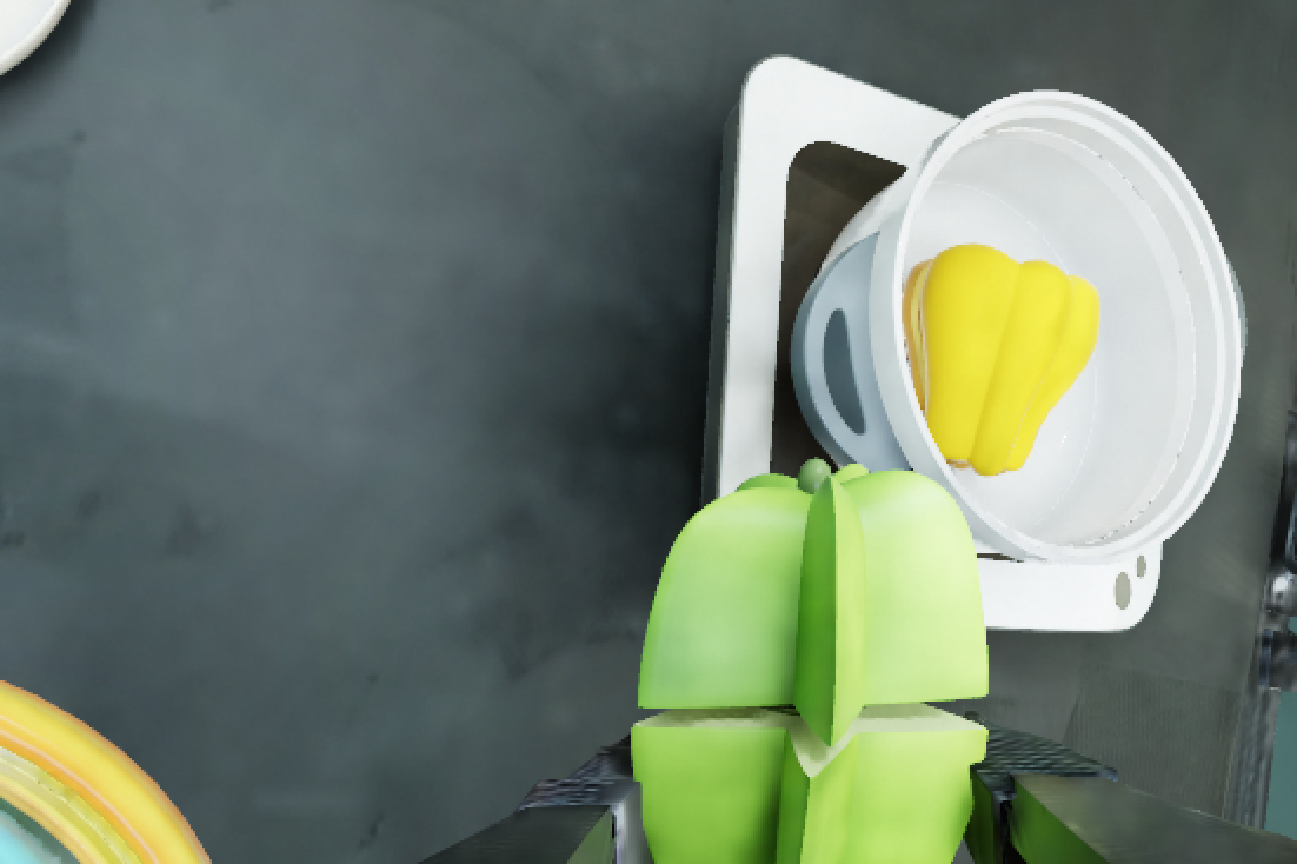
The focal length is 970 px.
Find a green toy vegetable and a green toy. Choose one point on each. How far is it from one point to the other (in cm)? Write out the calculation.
Green toy vegetable: at (867, 610), depth ≈ 12.4 cm
Green toy: at (789, 829), depth ≈ 11.9 cm
Offset across the image ≈ 2.8 cm
Depth offset = 12.4 − 11.9 = 0.5 cm
Straight-line distance = √(offset across the image² + depth offset²) = √(2.8² + 0.5²) = 2.8 cm
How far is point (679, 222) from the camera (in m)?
0.29
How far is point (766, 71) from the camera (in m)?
0.26
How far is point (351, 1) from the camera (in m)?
0.24
